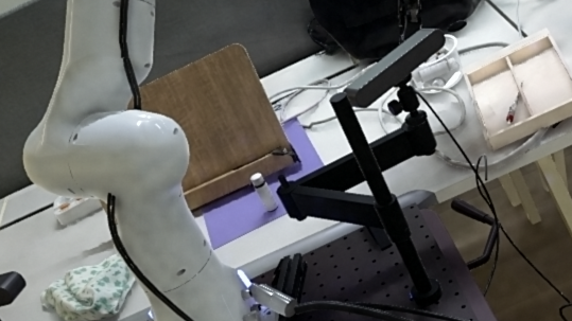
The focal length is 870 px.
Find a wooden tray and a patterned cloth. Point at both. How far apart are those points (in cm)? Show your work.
Wooden tray: at (560, 97), depth ≈ 152.7 cm
Patterned cloth: at (99, 296), depth ≈ 155.7 cm
Difference in the image plane ≈ 89.2 cm
Depth difference = 155.7 − 152.7 = 3.0 cm
Total distance = √(difference in the image plane² + depth difference²) = √(89.2² + 3.0²) = 89.3 cm
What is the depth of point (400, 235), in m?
1.150
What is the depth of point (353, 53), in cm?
199.6
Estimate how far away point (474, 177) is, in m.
1.479
